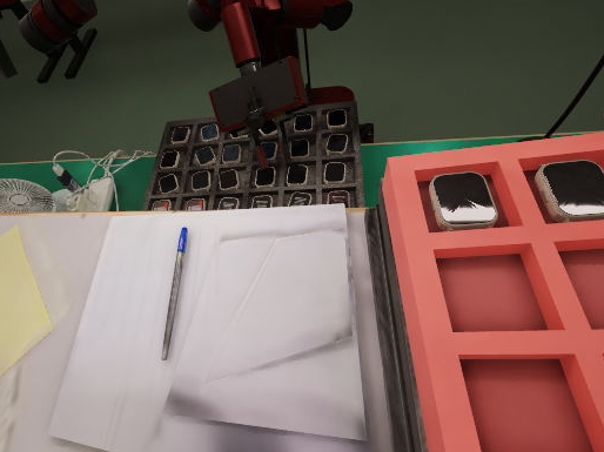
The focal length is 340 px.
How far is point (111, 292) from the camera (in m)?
0.386
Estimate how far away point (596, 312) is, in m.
0.206
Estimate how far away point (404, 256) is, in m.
0.239
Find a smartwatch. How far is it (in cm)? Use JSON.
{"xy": [582, 194], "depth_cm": 22.9}
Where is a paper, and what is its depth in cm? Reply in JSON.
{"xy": [272, 311], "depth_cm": 32.8}
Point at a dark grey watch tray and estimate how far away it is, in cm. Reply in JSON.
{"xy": [355, 179], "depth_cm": 62.4}
